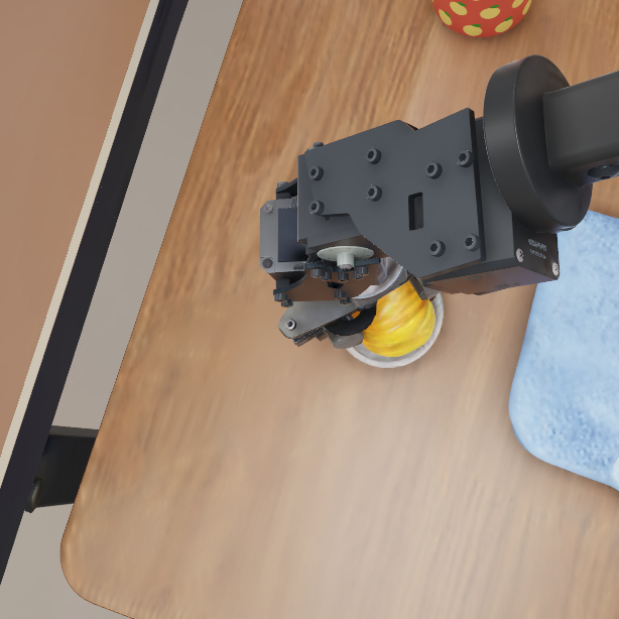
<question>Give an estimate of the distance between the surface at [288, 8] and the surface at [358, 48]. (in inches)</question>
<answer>2.2</answer>
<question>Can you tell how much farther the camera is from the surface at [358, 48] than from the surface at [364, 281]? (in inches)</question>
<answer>8.6</answer>
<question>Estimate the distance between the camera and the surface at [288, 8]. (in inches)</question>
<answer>21.1</answer>
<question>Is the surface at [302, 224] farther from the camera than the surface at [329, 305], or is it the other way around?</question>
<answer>surface at [329, 305]</answer>
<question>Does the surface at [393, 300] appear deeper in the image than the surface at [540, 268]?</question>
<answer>yes</answer>
